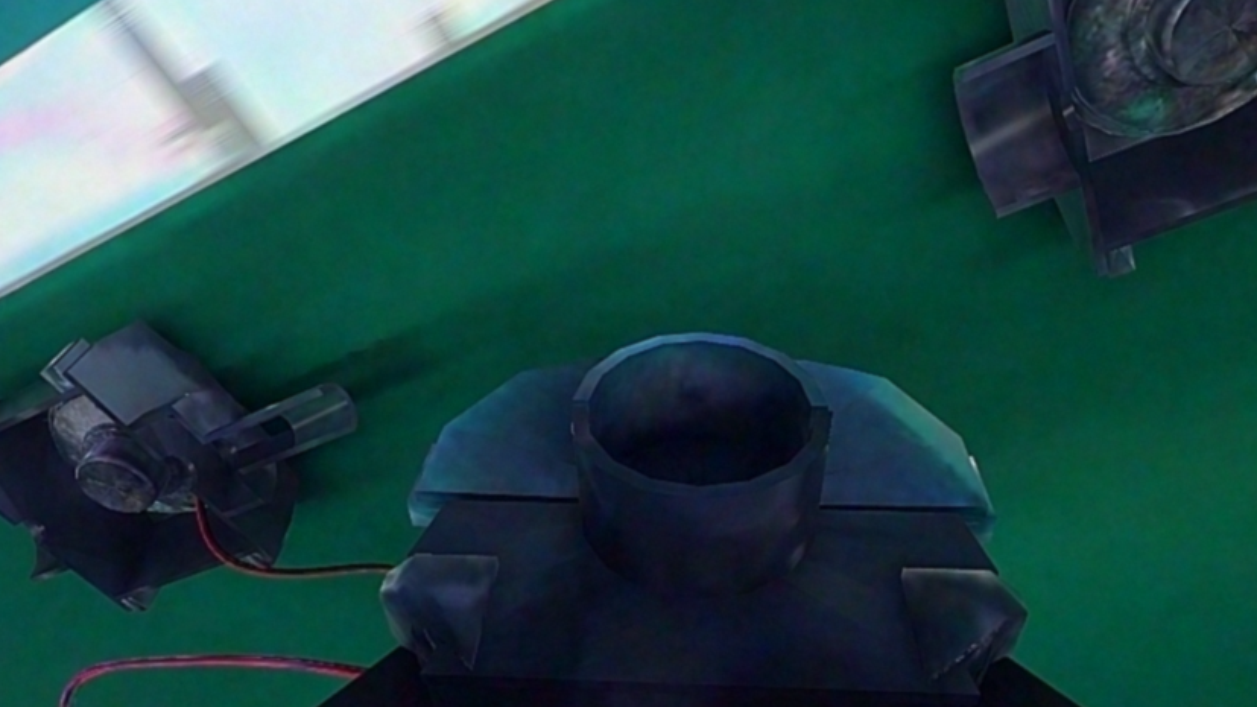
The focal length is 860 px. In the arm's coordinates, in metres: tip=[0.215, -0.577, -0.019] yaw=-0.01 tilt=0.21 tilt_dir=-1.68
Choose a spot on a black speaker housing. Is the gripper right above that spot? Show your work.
Black speaker housing: pixel (1154, 50)
Going straight down, the gripper lands at: (693, 580)
Offset right in the picture: about 0.080 m
Offset up in the picture: about 0.048 m
Picture right, in the arm's axes = (cos(yaw), sin(yaw)) = (cos(-0.01), sin(-0.01)) = (1.000, -0.010)
Picture up, in the arm's axes = (-sin(yaw), cos(yaw)) = (0.010, 1.000)
Move = offset right * picture right + offset up * picture up = 0.080 * (1.000, -0.010) + 0.048 * (0.010, 1.000) = (0.080, 0.047) m
Target = tip + move = (0.215, -0.577) + (0.080, 0.047) = (0.295, -0.530) m
Distance to move = sqrt(0.080^2 + 0.047^2) = 0.093 m
Lined up (within 0.02 m)? 0.093 >= 0.02, so no
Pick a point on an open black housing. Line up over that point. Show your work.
Open black housing: pixel (155, 469)
Going straight down, the gripper lands at: (693, 580)
Offset right in the picture: about -0.139 m
Offset up in the picture: about -0.051 m, ignoring height (the point only appears above the landing spot because of the viewpoint)
Picture right, in the arm's axes = (cos(yaw), sin(yaw)) = (cos(-0.01), sin(-0.01)) = (1.000, -0.010)
Picture up, in the arm's axes = (-sin(yaw), cos(yaw)) = (0.010, 1.000)
Move = offset right * picture right + offset up * picture up = -0.139 * (1.000, -0.010) + (-0.051) * (0.010, 1.000) = (-0.140, -0.050) m
Target = tip + move = (0.215, -0.577) + (-0.140, -0.050) = (0.075, -0.627) m
Distance to move = sqrt((-0.140)^2 + (-0.050)^2) = 0.149 m
Lined up before moving (within 0.02 m)? 0.149 >= 0.02, so no
